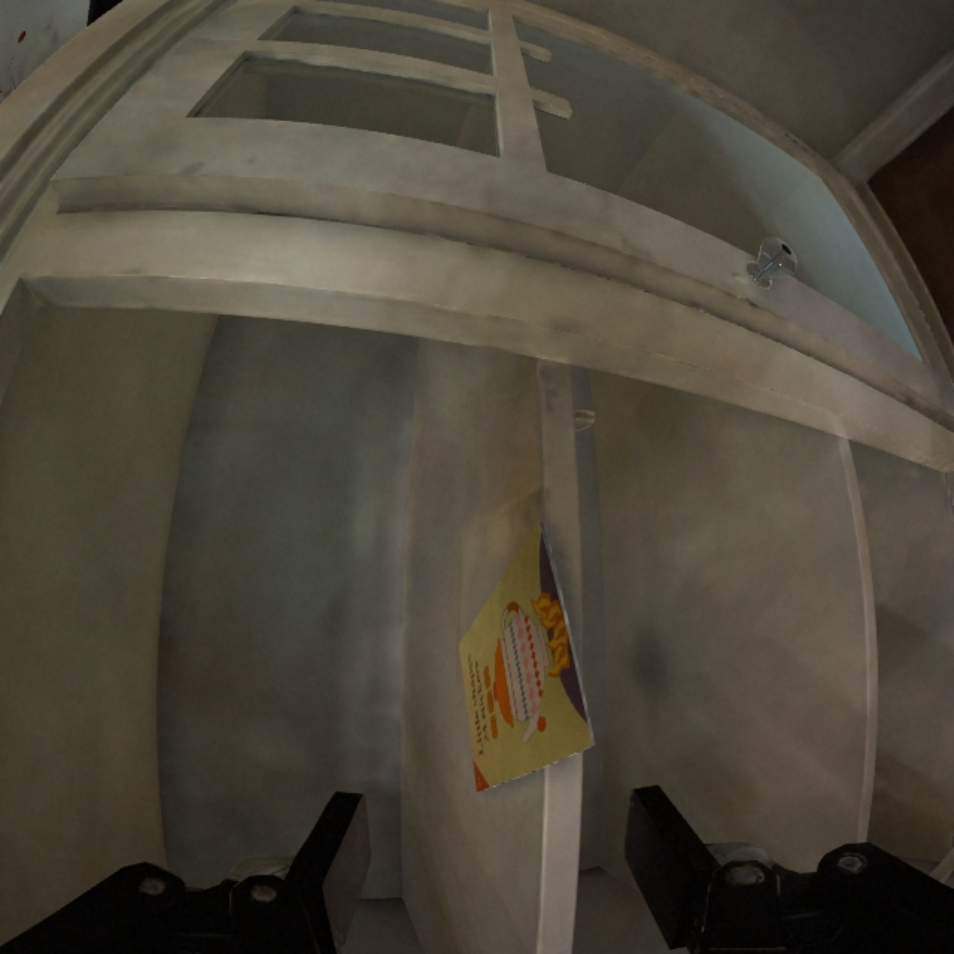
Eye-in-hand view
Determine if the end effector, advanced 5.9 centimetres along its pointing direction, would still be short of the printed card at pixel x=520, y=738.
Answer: yep
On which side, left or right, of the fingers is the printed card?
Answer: right
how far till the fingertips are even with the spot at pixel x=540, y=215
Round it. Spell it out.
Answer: ten centimetres
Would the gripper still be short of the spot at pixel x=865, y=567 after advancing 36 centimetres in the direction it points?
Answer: nope
